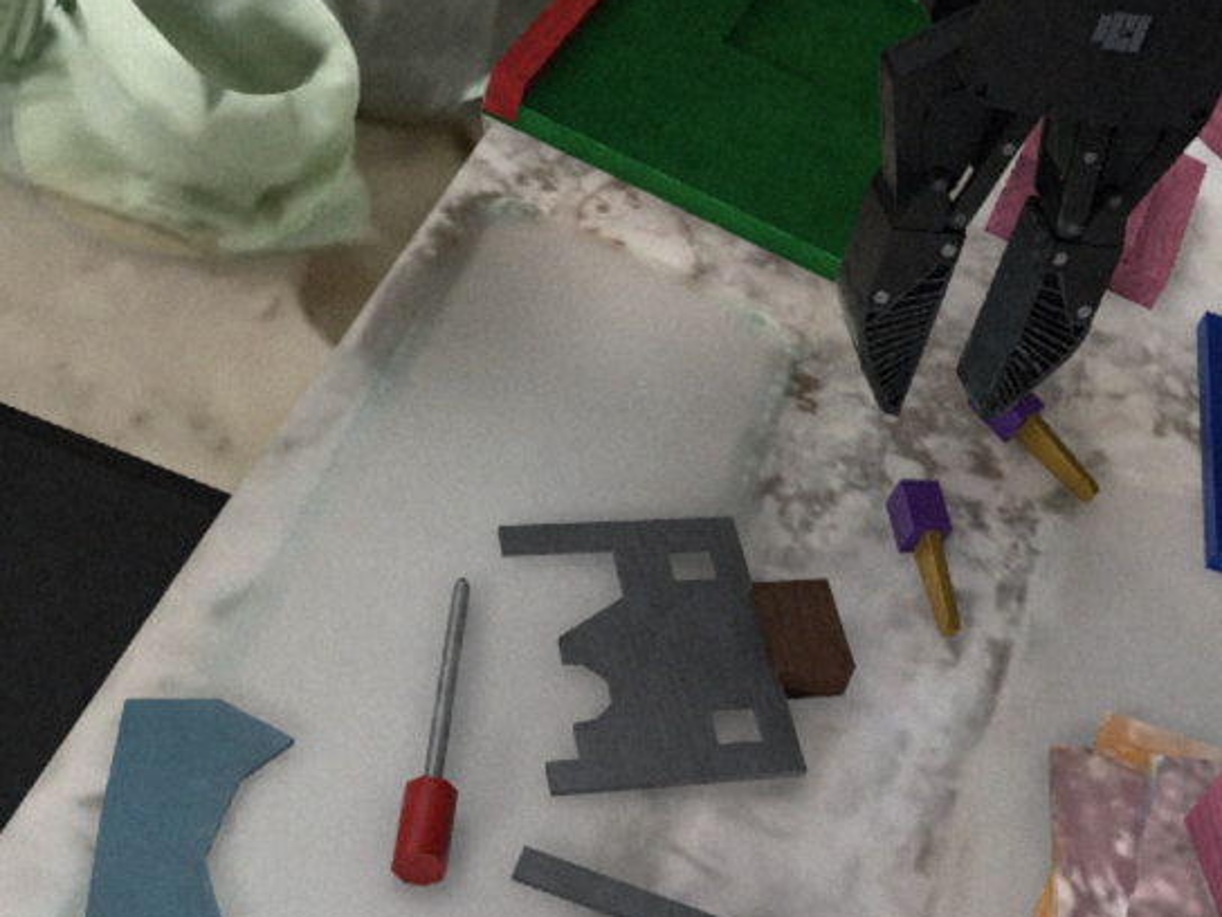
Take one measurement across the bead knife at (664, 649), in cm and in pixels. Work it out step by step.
Physical span ≈ 8.6 cm
Endpoints: (561, 658), (846, 636)
Span in pixels = √((846 - 561)² + (658 - 636)²) = 286 px
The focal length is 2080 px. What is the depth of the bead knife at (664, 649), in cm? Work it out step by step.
Distance from the camera = focal length × physical span / span in pixels = 2080 × 8.6 / 286 = 62.5 cm
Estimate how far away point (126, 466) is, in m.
1.31
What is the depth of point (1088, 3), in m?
0.55
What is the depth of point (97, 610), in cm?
123.1
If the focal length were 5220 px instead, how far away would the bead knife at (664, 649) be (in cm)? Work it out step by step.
Distance from the camera = focal length × physical span / span in pixels = 5220 × 8.6 / 286 = 157.0 cm
